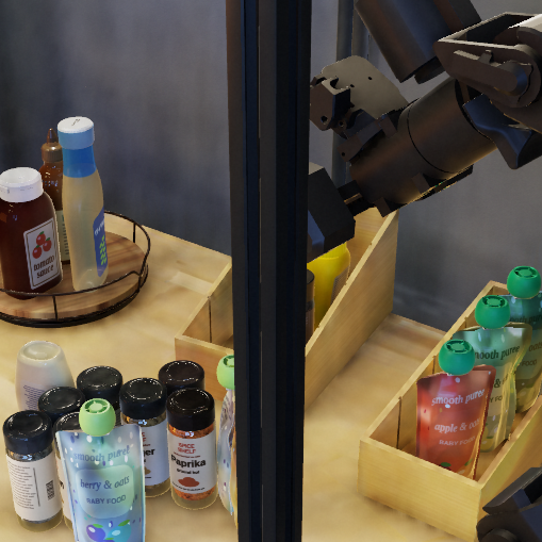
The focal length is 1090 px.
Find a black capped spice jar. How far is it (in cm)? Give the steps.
Location: (203, 483)
Edges: (169, 465), (217, 464)
Size in the image = √((217 − 169)² + (465 − 464)²) = 48 px
True size ≈ 4.4 cm
Depth = focal length × true size / size in the image = 1090 × 4.4 / 48 = 99.9 cm
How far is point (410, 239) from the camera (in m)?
1.508
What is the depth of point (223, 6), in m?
1.537
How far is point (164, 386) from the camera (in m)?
1.019
